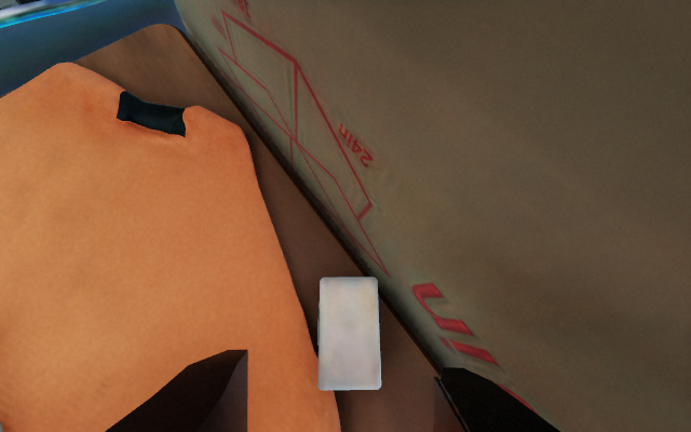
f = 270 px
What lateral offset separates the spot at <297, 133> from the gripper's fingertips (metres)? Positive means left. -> 0.018
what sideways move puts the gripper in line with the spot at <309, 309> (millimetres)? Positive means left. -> 15
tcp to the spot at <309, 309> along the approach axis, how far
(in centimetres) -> 5.7
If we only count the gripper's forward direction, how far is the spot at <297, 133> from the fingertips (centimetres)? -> 5.3
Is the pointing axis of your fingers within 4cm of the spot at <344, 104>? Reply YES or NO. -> NO
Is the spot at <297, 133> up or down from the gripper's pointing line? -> up
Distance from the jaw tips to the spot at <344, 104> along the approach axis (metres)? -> 0.008
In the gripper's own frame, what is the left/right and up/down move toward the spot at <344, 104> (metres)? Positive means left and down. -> -0.002, -0.072
